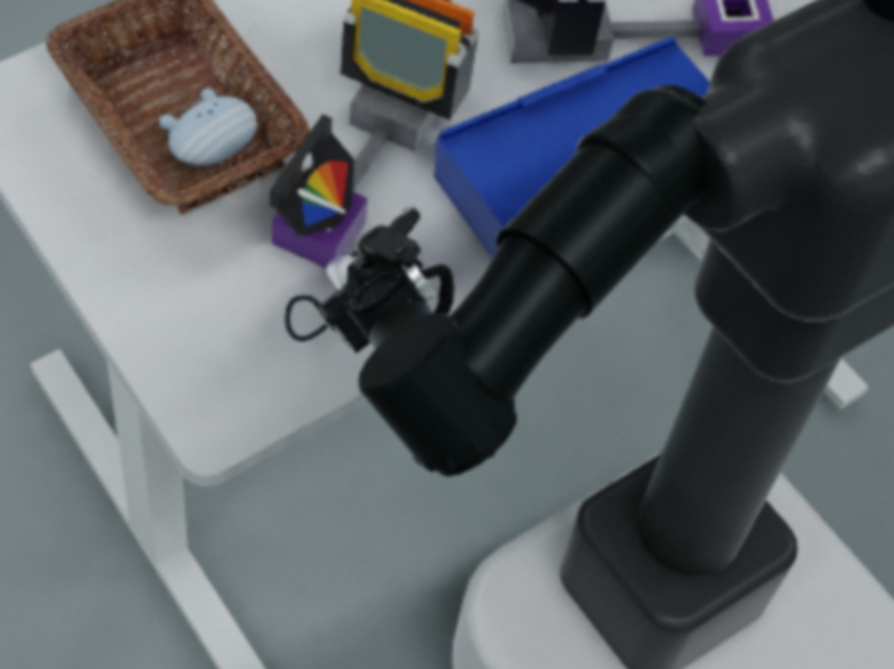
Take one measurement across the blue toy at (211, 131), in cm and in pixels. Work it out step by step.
True size ~ 7.0 cm
Edge pixels: (195, 105), (229, 158)
Size in pixels = sqrt((229 - 195)**2 + (158 - 105)**2) = 63 px
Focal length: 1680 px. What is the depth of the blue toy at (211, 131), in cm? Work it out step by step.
Depth = focal length * true size / size in pixels = 1680 * 7.0 / 63 = 186.7 cm
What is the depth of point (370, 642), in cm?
237.0
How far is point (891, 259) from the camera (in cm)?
131.8
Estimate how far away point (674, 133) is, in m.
1.244
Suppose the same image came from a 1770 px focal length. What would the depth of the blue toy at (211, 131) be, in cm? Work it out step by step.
Depth = focal length * true size / size in pixels = 1770 * 7.0 / 63 = 196.7 cm
